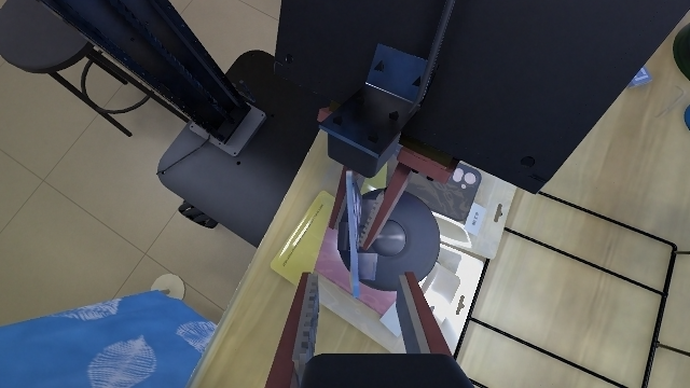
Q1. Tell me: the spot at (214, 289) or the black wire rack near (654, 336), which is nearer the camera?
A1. The black wire rack near (654, 336) is closer to the camera.

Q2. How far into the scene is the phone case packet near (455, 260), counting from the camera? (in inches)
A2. Roughly 13.6 in from the viewpoint.

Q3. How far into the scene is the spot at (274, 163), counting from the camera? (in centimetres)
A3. About 84.3 cm.

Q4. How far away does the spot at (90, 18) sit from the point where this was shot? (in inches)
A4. Depth: 16.6 in.

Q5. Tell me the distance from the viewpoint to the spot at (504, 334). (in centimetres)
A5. About 33.0 cm from the camera.

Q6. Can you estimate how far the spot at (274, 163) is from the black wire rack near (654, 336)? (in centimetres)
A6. They're about 83.0 cm apart.

